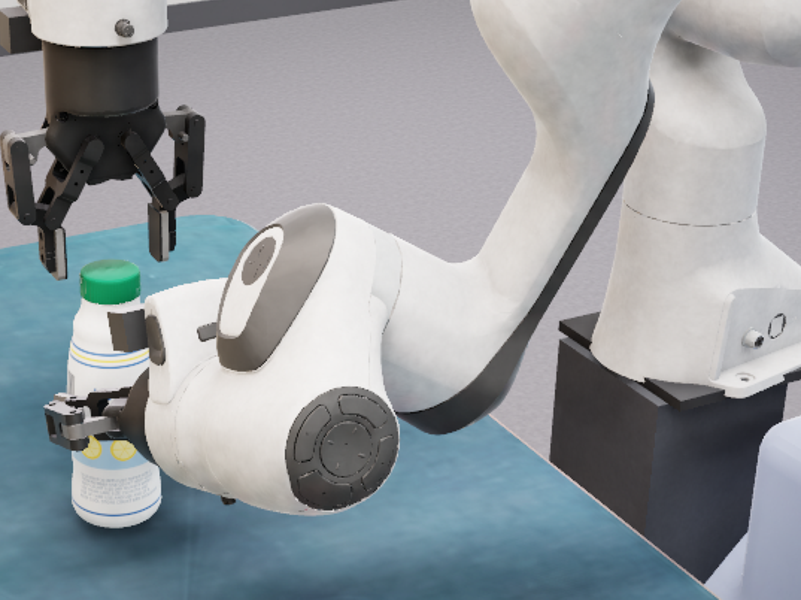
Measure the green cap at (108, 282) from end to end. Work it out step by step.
Actual size ≈ 4.2 cm
Edges: (79, 282), (140, 282)
Size in pixels = 140 − 79 = 61 px
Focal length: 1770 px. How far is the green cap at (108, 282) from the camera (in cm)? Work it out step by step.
Depth = focal length × actual size / size in pixels = 1770 × 4.2 / 61 = 121.9 cm
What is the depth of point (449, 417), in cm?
105.8
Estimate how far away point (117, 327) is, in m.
1.105
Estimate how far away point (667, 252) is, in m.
1.451
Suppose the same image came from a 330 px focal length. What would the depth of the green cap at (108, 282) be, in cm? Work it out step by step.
Depth = focal length × actual size / size in pixels = 330 × 4.2 / 61 = 22.7 cm
